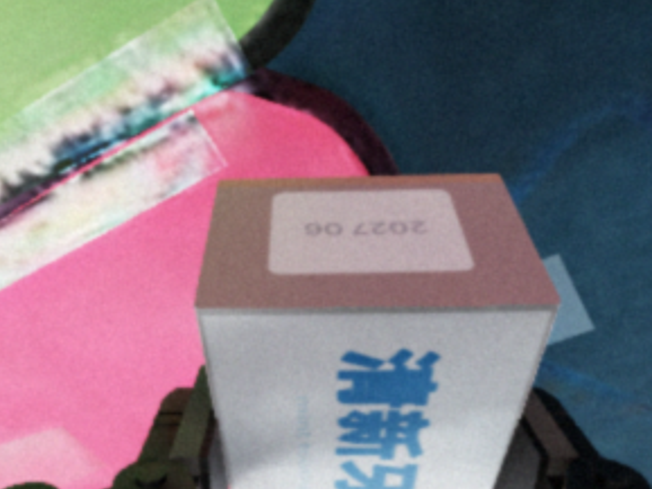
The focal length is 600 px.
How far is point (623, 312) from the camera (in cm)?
26.9
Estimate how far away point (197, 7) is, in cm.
17.8
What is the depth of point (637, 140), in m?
0.212
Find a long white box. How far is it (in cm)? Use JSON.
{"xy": [382, 467], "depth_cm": 12.2}
